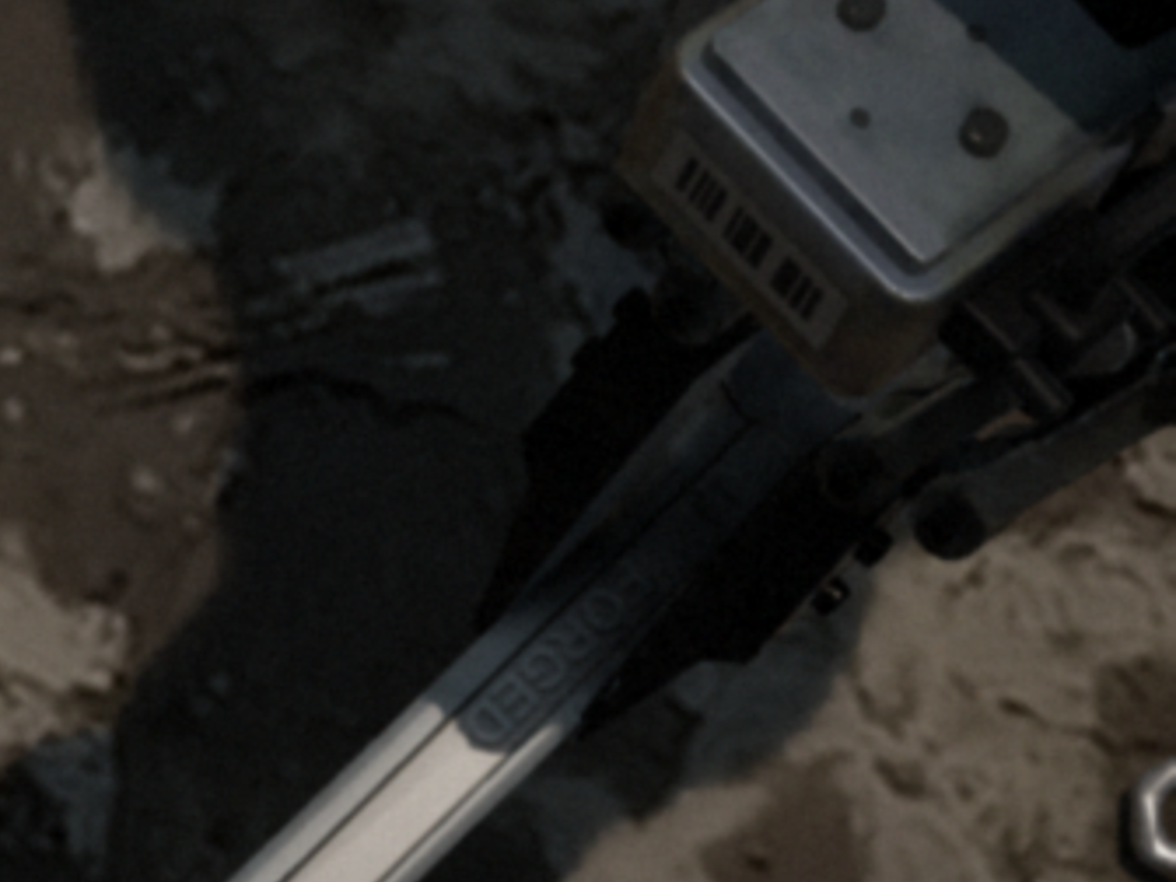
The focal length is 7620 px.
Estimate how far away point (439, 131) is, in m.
1.289
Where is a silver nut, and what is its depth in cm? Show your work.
Location: (1160, 852)
Endpoints: (1153, 767), (1153, 867)
Size in the image = 867 − 767 = 100 px
Physical size ≈ 1.6 cm
Depth = focal length × physical size / size in the image = 7620 × 1.6 / 100 = 121.9 cm
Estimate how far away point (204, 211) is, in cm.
128.9
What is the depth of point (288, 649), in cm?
127.8
